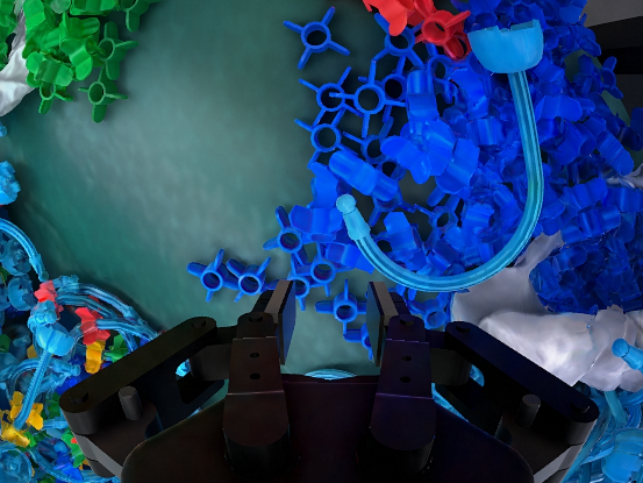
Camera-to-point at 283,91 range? 25.9 centimetres.
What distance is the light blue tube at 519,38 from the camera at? 14.5 centimetres.
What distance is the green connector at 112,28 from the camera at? 22.9 centimetres.
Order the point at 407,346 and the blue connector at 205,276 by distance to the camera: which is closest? The point at 407,346.
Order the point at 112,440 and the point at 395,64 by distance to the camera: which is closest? The point at 112,440.
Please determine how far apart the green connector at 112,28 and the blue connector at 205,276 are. 24.9 centimetres.
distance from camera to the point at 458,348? 9.7 centimetres.
